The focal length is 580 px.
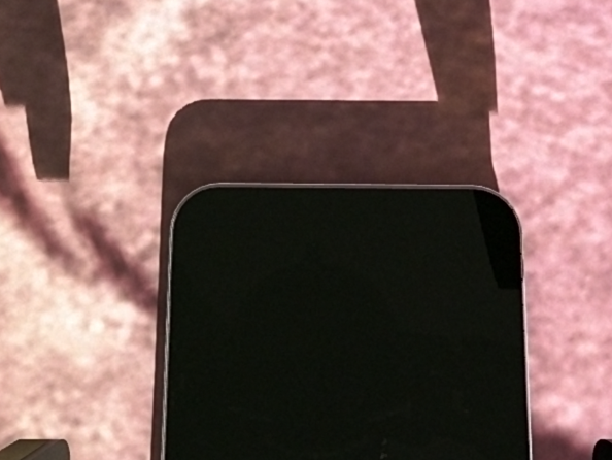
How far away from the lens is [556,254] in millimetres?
126

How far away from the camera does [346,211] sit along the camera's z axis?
0.117 m

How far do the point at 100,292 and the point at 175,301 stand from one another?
0.066ft

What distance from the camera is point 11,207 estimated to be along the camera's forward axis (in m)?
0.126

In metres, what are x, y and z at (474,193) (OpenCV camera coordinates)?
(0.034, -0.007, 0.118)

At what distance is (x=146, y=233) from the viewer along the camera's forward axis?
0.125 metres

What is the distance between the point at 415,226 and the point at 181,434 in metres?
0.061

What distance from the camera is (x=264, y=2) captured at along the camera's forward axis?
0.130 meters

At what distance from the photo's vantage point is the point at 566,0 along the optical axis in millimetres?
130

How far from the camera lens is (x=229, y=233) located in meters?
0.117

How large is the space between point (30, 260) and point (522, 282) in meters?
0.103

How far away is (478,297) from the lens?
11.6 cm

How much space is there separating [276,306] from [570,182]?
0.227 ft

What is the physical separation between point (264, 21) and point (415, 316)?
7.2 cm

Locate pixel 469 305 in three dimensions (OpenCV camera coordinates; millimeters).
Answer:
(32, 15, 116)

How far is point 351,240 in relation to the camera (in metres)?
0.117

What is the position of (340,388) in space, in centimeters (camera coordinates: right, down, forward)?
(0.7, 3.1, 11.5)
